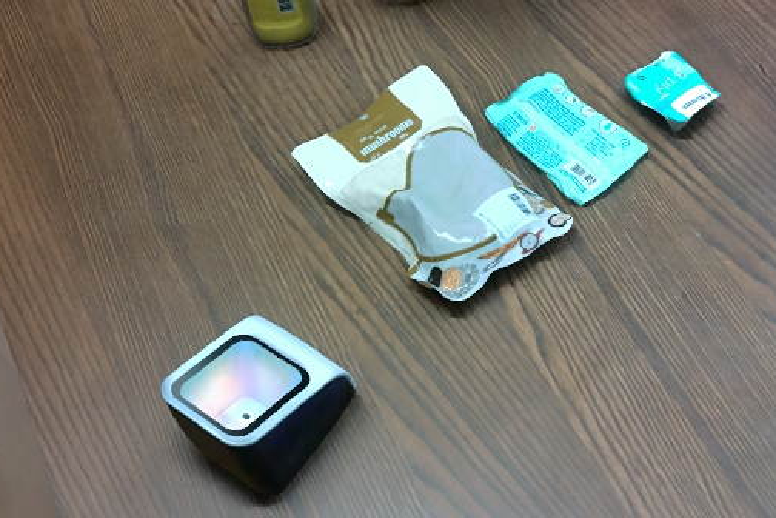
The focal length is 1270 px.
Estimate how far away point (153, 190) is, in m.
1.104
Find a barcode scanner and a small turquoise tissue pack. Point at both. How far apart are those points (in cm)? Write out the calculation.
Barcode scanner: pixel (259, 386), depth: about 92.9 cm
Small turquoise tissue pack: pixel (670, 88), depth: about 103.5 cm
Difference in the image plane: about 40.0 cm
Depth difference = 103.5 - 92.9 = 10.6 cm
Distance = sqrt(difference in the image plane^2 + depth difference^2) = sqrt(40.0^2 + 10.6^2) = 41.4 cm
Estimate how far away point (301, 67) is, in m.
1.154
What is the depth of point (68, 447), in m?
0.977
